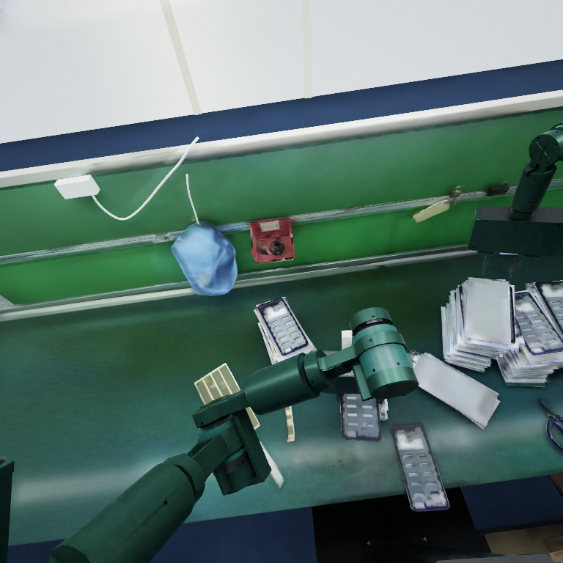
By my estimate, the grey rectangular panel at (281,327) is 77.1 cm from the camera.
From the lens, the white rectangular sheet at (481,294) is about 73.9 cm away.
The image puts the flat rectangular panel at (429,495) at a depth of 61.2 cm.
In this image, the depth of pixel (424,454) is roughly 66.0 cm.
The range from the camera to pixel (419,293) is 93.7 cm.
The image puts the light blue bag at (207,253) at a depth of 77.6 cm.
